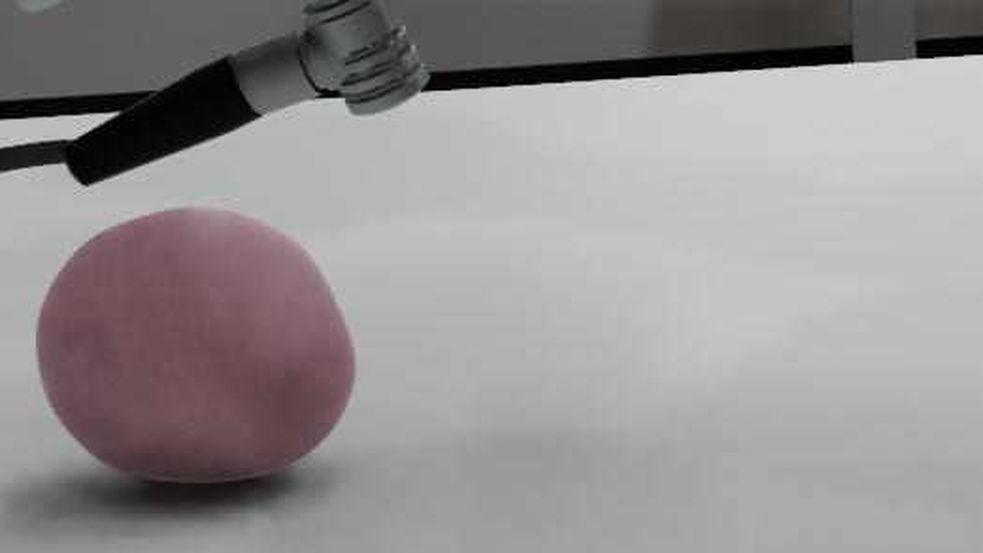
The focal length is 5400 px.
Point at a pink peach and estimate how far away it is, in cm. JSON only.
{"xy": [208, 308], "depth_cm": 113.5}
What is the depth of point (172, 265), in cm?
113.8
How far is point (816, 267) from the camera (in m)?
1.343
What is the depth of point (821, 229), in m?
1.388
